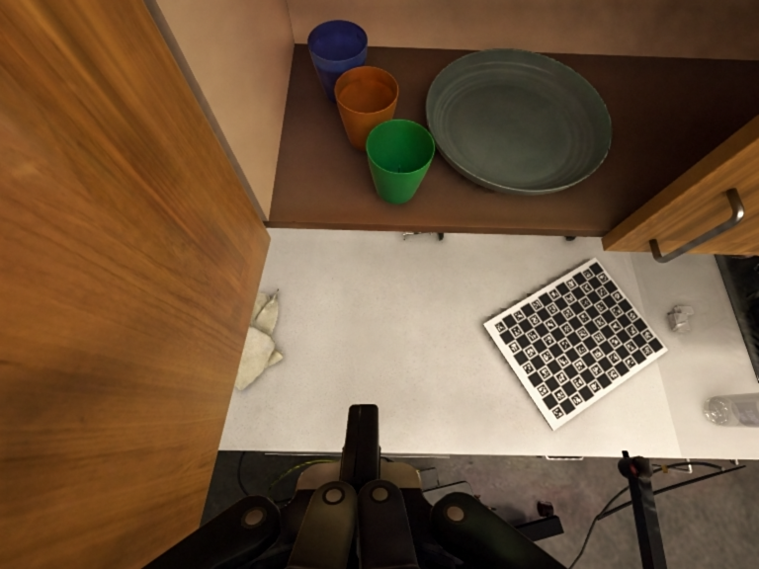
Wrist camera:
### If we only count the gripper's forward direction, how far is the green cup seen at (392, 153) from the fingertips? Use a full sentence.
In the gripper's forward direction, the gap from the tips to the green cup seen at (392, 153) measures 36.6 cm.

### What two moves in the plane normal to the approach direction would put the TCP in line with the green cup seen at (392, 153)? Use a full sentence.
In its own frame, the gripper should go toward the green cup seen at (392, 153) by 2.3 cm to the right and 12.7 cm up.

### Left or right: which way must the jaws travel to line up with the spot at pixel (1, 25)? Use a full sentence.
Measured against the claw, the spot at pixel (1, 25) lies left.

### Distance between end-effector fingertips and the spot at pixel (381, 133)? Use a full sentence.
From the end effector fingertips to the spot at pixel (381, 133) it is 36.9 cm.

### Give the along-axis distance from the fingertip plane to the spot at pixel (1, 25). Use a full sentence.
The approach depth from the fingertips to the spot at pixel (1, 25) is about 3.7 cm.

### Teleop question: on the wrist feed, do I drive up or down to aim at the spot at pixel (1, 25)? Use a full sentence.
To point straight at the spot at pixel (1, 25), the robot's hand shifts in its camera picture up.

### Give the horizontal offset in the image from the fingertips to the spot at pixel (12, 424). Use a full sentence.
With respect to the gripper tips, the lateral displacement of the spot at pixel (12, 424) is 15.4 cm to the left.

### The spot at pixel (12, 424) — how far ahead of the fingertips along the approach axis? Use a full sentence.
In the pointing direction, the distance still to close between the jaws and the spot at pixel (12, 424) is 1.5 cm.

